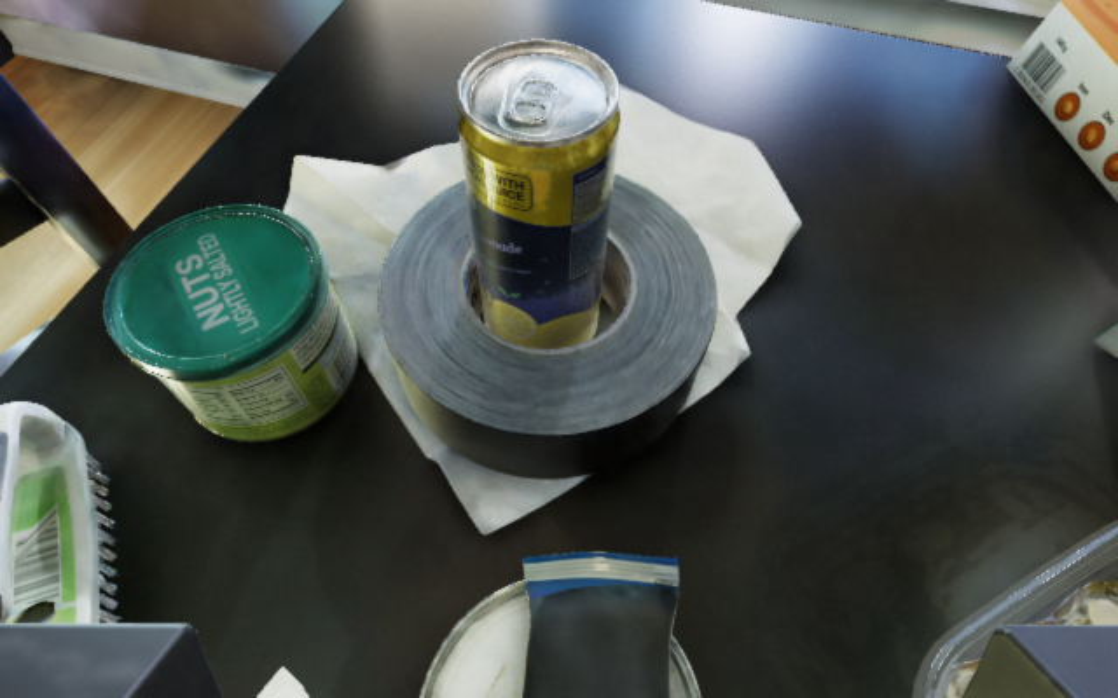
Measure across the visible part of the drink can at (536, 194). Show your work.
Actual span ≈ 5.3 cm
Edges: (468, 194), (610, 194)
Span in pixels = 610 - 468 = 142 px
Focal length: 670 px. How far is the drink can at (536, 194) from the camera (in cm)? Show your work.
Depth = focal length · actual span / span in pixels = 670 · 5.3 / 142 = 25.0 cm
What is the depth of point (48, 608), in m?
0.244
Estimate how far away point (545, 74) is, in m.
0.234
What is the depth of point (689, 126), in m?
0.428
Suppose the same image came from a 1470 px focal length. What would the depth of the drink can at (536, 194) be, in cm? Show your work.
Depth = focal length · actual span / span in pixels = 1470 · 5.3 / 142 = 54.9 cm
